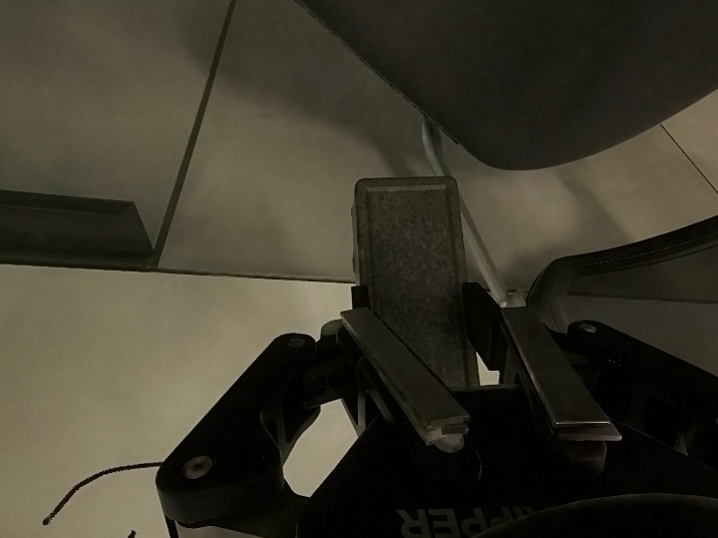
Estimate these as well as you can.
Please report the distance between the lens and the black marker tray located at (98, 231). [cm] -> 36.9
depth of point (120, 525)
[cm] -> 27.8
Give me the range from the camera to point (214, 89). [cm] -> 58.5
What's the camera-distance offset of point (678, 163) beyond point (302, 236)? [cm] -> 28.8
